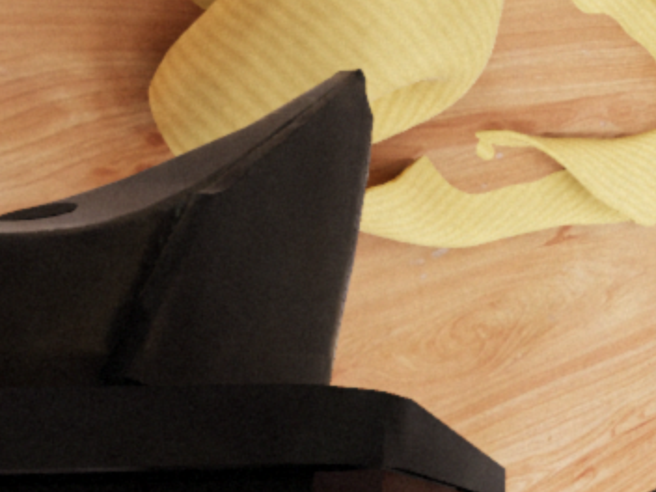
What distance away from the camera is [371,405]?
0.031 metres

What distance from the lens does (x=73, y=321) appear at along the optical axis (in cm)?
7.6

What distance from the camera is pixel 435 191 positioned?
31.1 centimetres

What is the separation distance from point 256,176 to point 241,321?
0.019 metres

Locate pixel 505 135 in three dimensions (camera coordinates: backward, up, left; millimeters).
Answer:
(-317, 52, -84)

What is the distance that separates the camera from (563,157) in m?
0.319

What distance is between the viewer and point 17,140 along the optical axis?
0.260m

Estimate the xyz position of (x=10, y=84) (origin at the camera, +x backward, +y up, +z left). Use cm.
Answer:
(-25.6, 5.2, 9.0)

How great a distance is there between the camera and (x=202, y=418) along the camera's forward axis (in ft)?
0.102

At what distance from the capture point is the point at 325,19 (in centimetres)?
21.6

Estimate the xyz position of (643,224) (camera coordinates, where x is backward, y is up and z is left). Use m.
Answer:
(-0.365, 0.011, -0.179)

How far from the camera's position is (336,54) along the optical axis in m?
0.216

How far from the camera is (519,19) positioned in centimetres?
31.5
